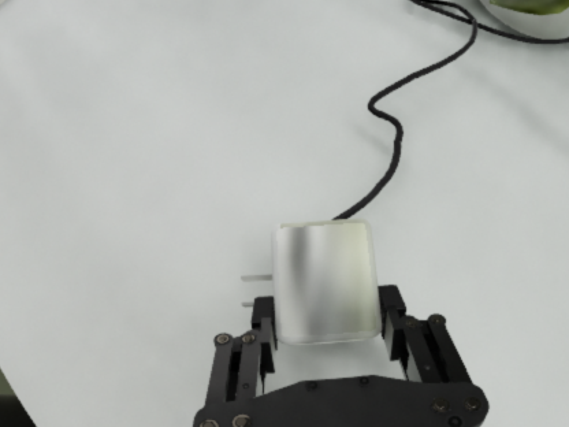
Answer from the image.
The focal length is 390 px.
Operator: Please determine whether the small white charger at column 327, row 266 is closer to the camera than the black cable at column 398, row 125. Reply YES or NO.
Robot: YES
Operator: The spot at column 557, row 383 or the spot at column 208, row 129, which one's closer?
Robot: The spot at column 557, row 383
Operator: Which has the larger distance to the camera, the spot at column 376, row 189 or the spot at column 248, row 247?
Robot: The spot at column 248, row 247
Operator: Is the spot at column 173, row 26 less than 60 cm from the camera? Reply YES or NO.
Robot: YES
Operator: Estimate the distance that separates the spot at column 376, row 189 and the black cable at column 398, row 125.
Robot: 5.0 cm
